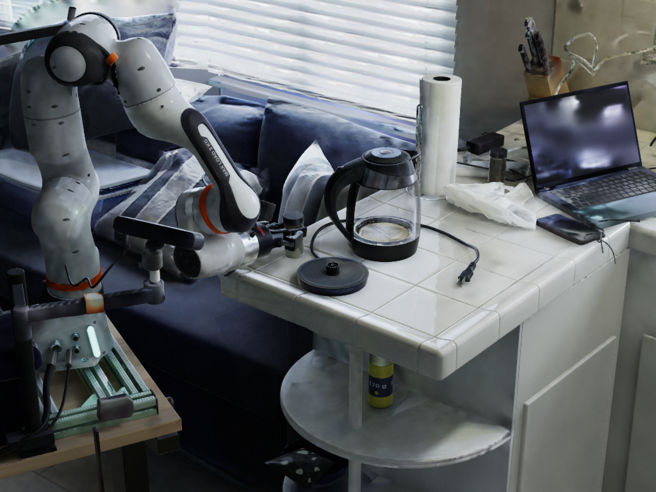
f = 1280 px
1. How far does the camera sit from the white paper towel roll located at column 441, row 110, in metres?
2.99
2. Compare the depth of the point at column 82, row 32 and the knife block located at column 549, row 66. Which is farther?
knife block located at column 549, row 66
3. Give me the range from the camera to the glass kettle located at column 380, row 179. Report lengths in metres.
2.69
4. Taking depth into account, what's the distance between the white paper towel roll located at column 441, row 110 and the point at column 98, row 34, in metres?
0.93
